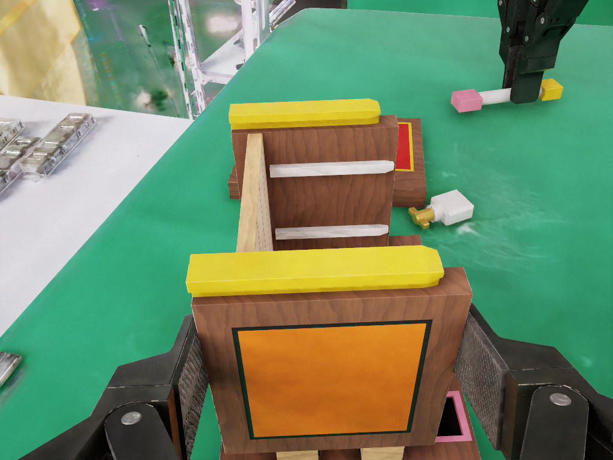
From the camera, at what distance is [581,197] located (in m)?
0.352

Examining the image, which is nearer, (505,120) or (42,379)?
(42,379)

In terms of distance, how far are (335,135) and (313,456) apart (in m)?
0.125

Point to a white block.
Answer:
(448, 211)

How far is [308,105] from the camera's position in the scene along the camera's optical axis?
22.9cm

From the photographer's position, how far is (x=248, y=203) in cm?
19.5

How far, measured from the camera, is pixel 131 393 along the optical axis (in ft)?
0.386

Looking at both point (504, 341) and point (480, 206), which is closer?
point (504, 341)

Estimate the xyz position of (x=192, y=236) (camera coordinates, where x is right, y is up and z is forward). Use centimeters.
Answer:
(-6.9, -0.4, 33.4)

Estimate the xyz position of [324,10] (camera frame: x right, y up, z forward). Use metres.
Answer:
(0.020, 0.243, 0.615)

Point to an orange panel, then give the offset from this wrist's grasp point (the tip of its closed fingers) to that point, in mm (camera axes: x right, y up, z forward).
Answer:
(306, 389), offset (-7, -18, -4)

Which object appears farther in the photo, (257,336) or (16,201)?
(16,201)

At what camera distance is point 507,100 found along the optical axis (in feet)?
1.383

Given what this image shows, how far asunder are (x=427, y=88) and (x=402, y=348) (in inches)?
14.21

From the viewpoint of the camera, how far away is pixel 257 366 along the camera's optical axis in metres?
0.154

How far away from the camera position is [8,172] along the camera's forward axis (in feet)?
1.918

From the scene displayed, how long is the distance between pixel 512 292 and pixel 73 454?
245 mm

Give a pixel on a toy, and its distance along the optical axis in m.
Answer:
(468, 102), 0.412 m

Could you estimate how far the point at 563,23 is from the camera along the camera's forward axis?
1.206 feet

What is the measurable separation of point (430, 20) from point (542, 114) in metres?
0.209
